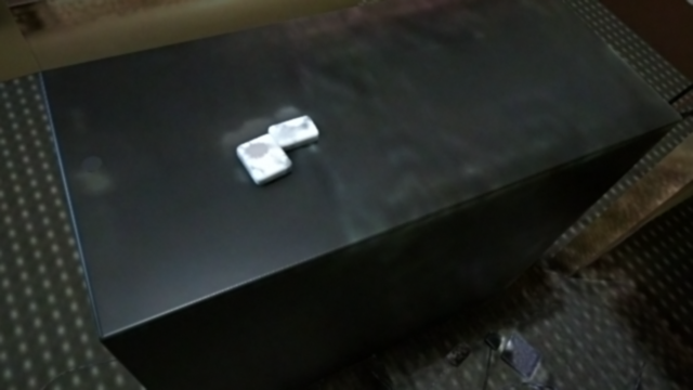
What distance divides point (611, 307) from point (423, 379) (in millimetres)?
378

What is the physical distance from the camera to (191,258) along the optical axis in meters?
0.335

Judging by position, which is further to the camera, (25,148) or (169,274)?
(25,148)

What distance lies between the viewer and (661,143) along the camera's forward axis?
112.0 cm

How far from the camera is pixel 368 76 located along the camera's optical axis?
45.1 cm

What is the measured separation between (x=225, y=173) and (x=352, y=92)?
0.137 meters

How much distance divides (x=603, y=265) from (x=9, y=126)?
44.08 inches

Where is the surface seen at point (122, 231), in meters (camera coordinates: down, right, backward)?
(0.025, -0.153, -0.340)

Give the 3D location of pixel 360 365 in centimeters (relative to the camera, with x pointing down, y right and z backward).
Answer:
(26.2, 2.1, -76.0)

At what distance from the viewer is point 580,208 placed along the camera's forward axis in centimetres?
59.1

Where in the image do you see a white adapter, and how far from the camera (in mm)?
[266, 161], 372 mm

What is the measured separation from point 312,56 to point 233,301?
0.235 meters

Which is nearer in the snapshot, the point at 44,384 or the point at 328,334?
the point at 328,334

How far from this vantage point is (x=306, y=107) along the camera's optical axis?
42.1cm

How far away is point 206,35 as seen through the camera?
861 mm

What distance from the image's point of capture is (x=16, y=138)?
886 millimetres

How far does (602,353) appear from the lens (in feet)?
2.719

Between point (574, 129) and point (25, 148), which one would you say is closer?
point (574, 129)
